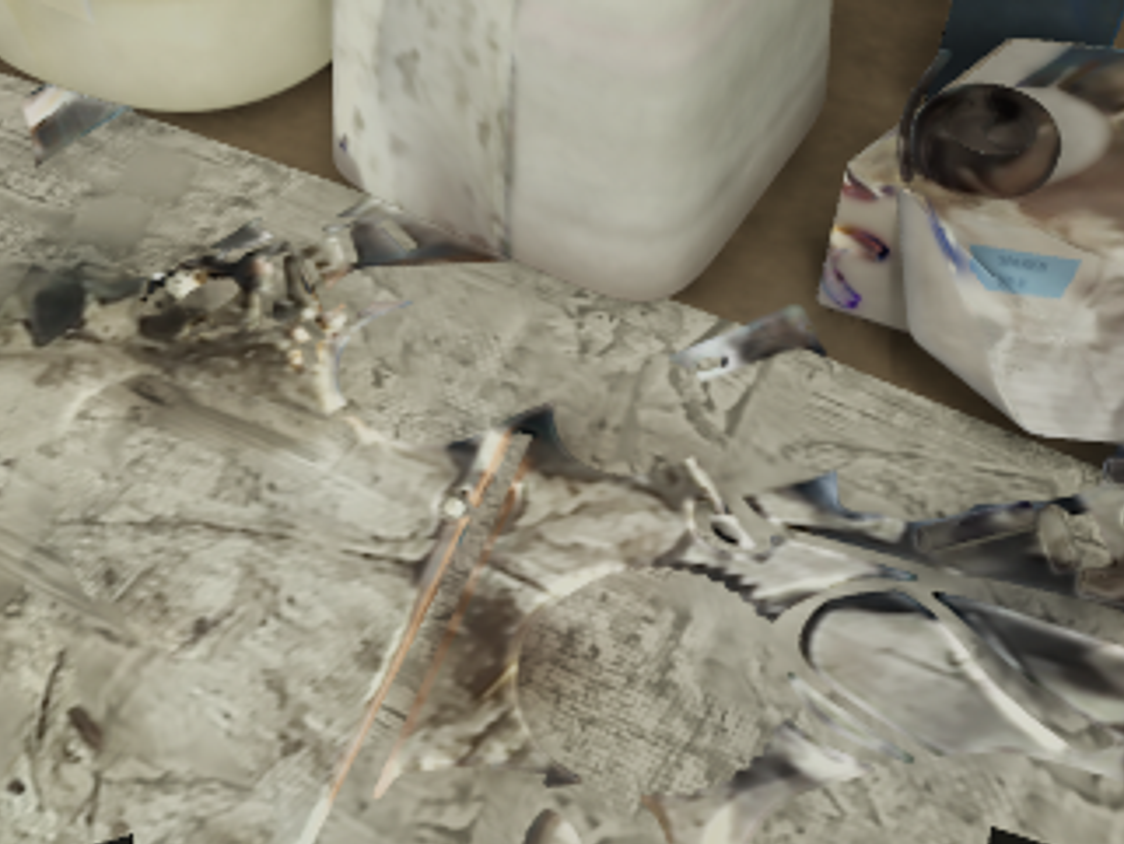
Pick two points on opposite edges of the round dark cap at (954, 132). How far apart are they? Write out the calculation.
Physical size ≈ 5.1 cm
Edge pixels: (906, 105), (1042, 181)
Size in the image = √((1042 - 906)² + (181 - 105)²) = 156 px
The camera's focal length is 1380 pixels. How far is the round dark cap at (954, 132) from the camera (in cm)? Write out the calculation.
Distance = focal length · physical size / size in the image = 1380 · 5.1 / 156 = 45.1 cm
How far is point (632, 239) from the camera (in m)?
0.50
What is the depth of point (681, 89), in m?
0.46
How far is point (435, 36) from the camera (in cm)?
48.3
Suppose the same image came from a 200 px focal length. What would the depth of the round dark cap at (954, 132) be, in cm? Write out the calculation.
Distance = focal length · physical size / size in the image = 200 · 5.1 / 156 = 6.5 cm
